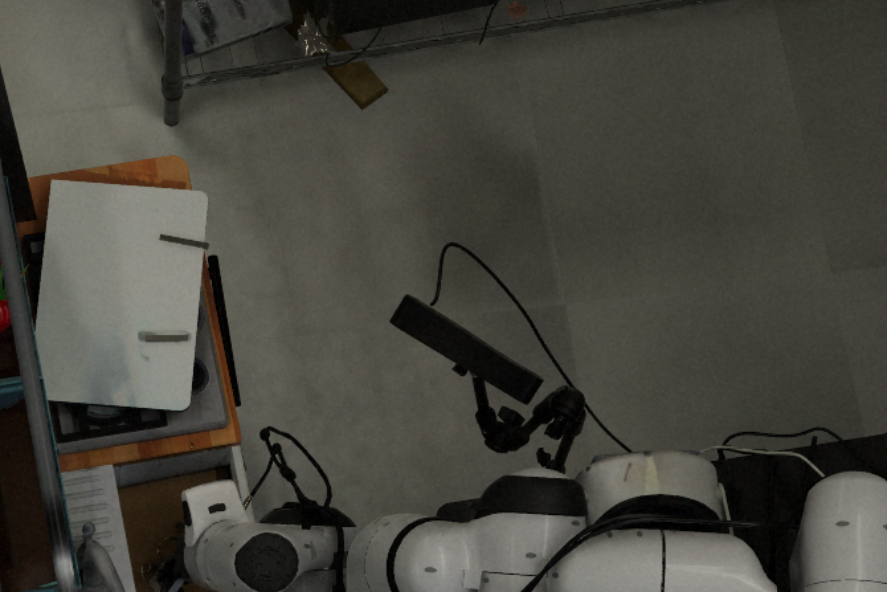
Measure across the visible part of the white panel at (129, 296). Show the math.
True size: about 19.7 cm
Opposite edges: (39, 287), (198, 304)
Size in pixels = sqrt((198 - 39)^2 + (304 - 287)^2) = 160 px
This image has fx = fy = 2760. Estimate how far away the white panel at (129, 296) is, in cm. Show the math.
Depth = focal length * true size / size in pixels = 2760 * 19.7 / 160 = 339.8 cm
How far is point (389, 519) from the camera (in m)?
2.95
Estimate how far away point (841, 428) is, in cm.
402.2
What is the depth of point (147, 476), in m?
3.45
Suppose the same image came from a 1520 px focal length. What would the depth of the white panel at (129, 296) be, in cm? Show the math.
Depth = focal length * true size / size in pixels = 1520 * 19.7 / 160 = 187.2 cm
